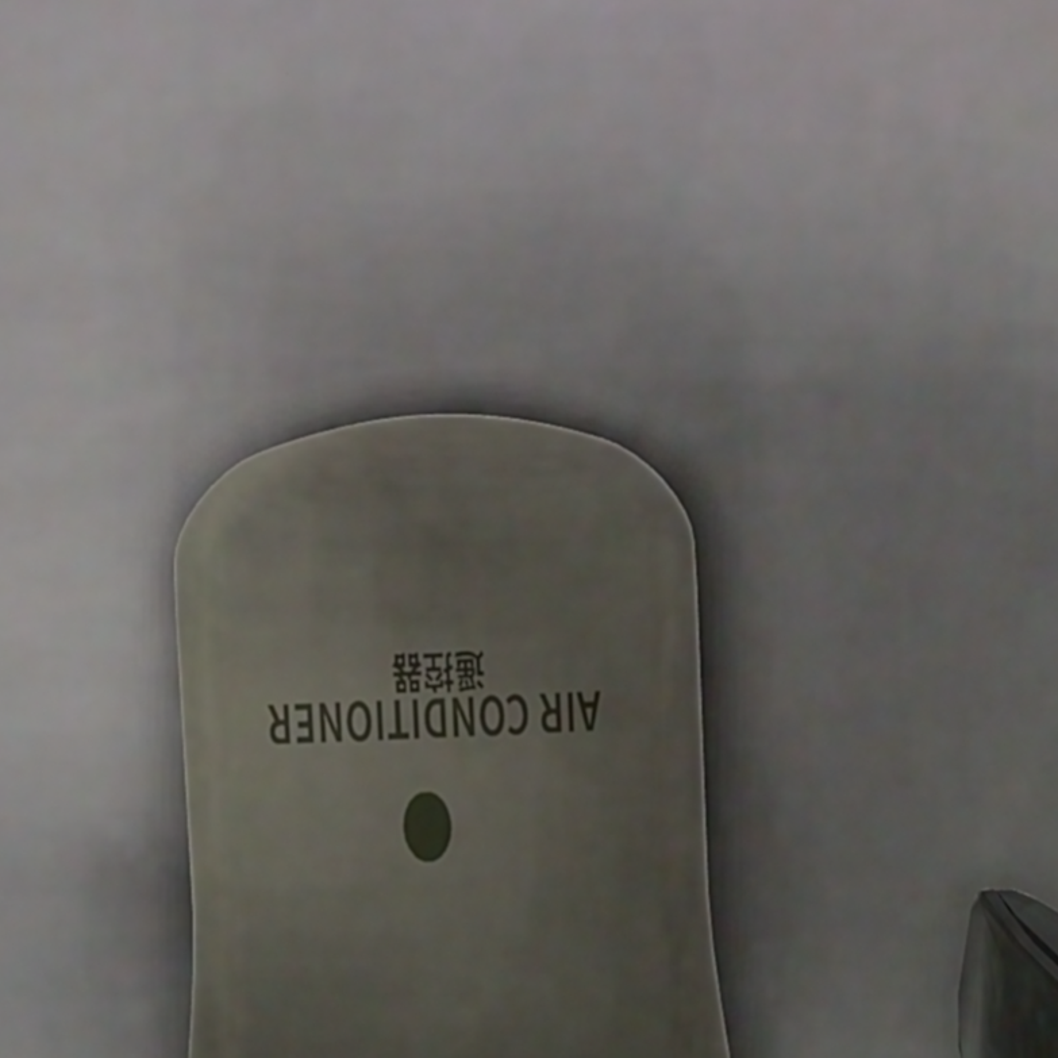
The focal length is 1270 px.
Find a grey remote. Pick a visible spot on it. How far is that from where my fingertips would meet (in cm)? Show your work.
Where the fingertips would meet: at (438, 992), depth ≈ 9.3 cm
Grey remote: at (343, 684), depth ≈ 10.4 cm
Ahead = object depth - fingertip depth = 10.4 - 9.3 = 1.1 cm
Right of the fingertips ≈ -0.8 cm
Down from the fingertips ≈ -2.1 cm
Distance = √(ahead² + right² + down²) = √(1.1² + (-0.8)² + (-2.1)²) = 2.5 cm
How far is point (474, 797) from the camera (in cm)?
10.5
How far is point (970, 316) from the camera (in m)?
0.119
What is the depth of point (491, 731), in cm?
10.4
